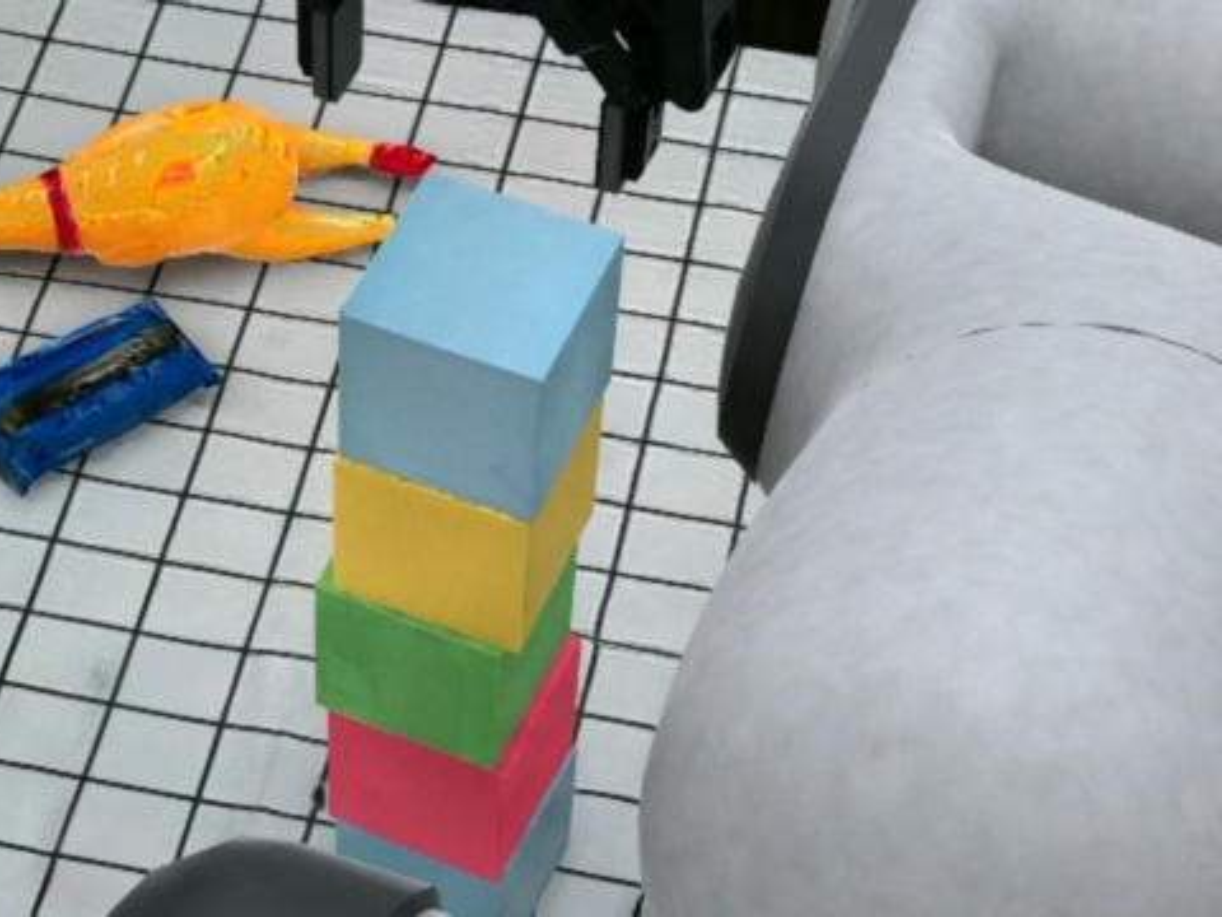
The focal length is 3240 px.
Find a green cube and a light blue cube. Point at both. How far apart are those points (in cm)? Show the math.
Green cube: at (393, 681), depth: about 114.7 cm
Light blue cube: at (492, 296), depth: about 102.7 cm
Gap across the image: about 13.4 cm
Depth gap = 114.7 - 102.7 = 12.0 cm
Distance = sqrt(gap across the image^2 + depth gap^2) = sqrt(13.4^2 + 12.0^2) = 18.0 cm
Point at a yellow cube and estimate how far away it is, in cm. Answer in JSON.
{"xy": [388, 566], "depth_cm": 110.4}
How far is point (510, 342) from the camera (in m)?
1.014
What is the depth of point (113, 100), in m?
1.580
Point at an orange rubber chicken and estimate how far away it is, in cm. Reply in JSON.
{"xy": [204, 189], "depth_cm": 146.5}
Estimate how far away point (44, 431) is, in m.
1.416
